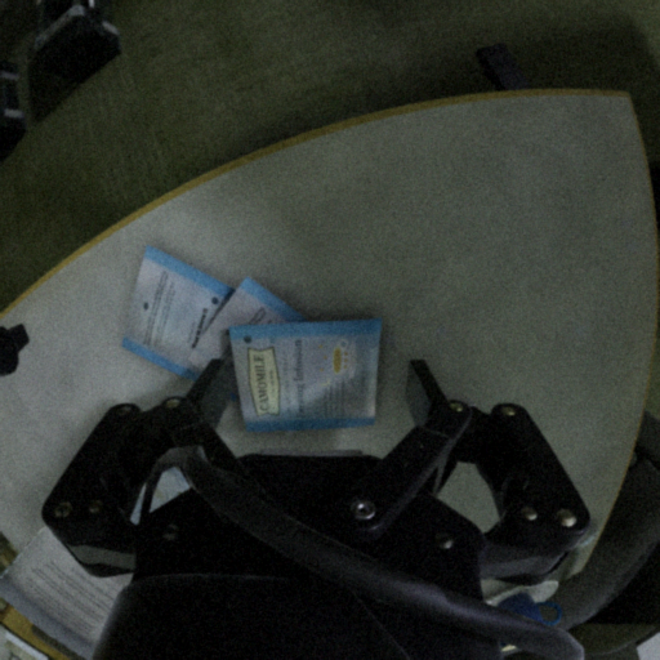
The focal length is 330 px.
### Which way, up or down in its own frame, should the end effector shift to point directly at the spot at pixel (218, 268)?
up

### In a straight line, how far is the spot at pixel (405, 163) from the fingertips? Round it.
11 cm

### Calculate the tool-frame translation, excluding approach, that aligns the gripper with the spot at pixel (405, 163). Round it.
4 cm right / 10 cm up

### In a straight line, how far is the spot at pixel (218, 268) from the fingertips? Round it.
7 cm

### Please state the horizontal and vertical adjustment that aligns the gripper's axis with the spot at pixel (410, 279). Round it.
5 cm right / 4 cm up

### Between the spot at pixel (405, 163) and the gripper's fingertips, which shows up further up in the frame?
the spot at pixel (405, 163)

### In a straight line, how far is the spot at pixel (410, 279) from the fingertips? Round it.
6 cm

